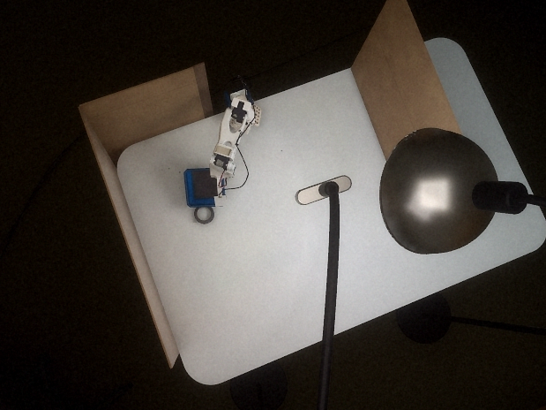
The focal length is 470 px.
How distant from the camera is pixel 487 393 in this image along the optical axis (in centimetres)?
211.8

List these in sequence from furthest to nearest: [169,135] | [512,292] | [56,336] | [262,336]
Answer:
1. [512,292]
2. [56,336]
3. [169,135]
4. [262,336]

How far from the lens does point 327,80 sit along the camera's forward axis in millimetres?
1541

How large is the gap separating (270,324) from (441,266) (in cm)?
55.2

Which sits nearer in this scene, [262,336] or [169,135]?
[262,336]

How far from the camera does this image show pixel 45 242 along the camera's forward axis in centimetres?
212.1

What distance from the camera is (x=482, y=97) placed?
1.562 metres

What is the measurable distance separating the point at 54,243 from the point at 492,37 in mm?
2359

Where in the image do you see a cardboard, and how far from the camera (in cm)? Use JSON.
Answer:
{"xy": [145, 102], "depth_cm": 124.8}

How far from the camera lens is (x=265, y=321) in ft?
4.581

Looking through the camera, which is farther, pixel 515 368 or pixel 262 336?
pixel 515 368

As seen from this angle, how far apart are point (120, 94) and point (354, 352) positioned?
1.521 metres

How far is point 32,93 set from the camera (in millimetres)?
2239

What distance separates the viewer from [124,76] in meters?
2.280

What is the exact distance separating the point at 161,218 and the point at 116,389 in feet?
3.086

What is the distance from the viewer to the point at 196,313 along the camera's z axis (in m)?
1.389

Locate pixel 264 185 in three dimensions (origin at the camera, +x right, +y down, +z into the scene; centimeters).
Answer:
(-2.7, -6.1, 146.8)

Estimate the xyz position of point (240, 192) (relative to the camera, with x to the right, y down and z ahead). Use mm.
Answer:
(-100, -39, 1460)
